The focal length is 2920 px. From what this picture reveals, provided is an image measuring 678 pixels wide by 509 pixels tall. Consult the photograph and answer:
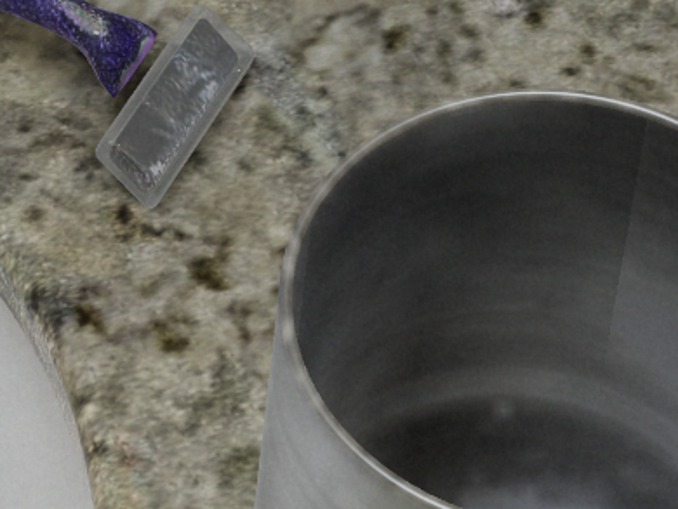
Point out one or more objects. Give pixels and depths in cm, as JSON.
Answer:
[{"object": "silver metal cup", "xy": [550, 485], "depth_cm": 51.0}]

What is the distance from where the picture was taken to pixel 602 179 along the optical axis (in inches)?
17.66

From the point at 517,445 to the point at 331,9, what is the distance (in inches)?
4.75

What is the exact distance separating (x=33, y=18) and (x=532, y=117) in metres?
0.151

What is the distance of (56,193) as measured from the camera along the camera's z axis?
559 mm

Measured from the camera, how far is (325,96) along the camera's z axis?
0.576 meters

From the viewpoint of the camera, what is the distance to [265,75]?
22.80 inches

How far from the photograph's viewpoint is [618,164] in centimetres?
44.4

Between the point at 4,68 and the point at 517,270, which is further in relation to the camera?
the point at 4,68

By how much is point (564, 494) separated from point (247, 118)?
0.358ft

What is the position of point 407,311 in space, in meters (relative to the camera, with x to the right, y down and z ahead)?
(0.011, 0.009, 0.474)

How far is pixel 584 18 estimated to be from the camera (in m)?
0.591

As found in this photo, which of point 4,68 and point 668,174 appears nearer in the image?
point 668,174

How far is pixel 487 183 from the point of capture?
451 millimetres

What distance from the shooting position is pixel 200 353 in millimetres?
538

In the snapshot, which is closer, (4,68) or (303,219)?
(303,219)

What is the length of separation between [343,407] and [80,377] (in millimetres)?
68

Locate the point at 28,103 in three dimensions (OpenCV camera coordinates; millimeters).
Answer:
(-61, -30, 572)
